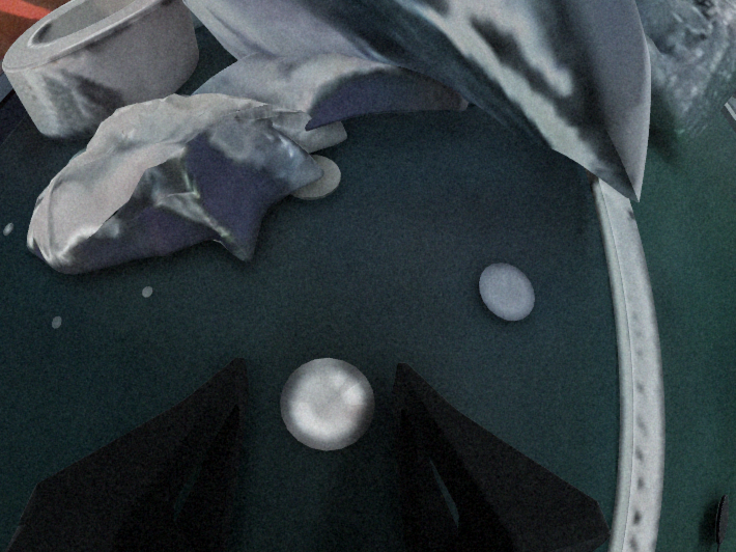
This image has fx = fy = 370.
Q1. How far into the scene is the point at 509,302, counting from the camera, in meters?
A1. 0.141 m

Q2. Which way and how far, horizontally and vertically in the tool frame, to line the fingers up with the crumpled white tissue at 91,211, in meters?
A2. 0.096 m left and 0.045 m up

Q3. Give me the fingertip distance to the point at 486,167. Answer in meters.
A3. 0.137 m

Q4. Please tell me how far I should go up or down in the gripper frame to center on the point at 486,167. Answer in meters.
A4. 0.047 m up

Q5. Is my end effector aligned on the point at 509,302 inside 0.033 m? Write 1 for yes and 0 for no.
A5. 0

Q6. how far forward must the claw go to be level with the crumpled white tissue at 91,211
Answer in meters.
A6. 0.043 m

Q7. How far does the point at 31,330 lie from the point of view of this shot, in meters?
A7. 0.127 m

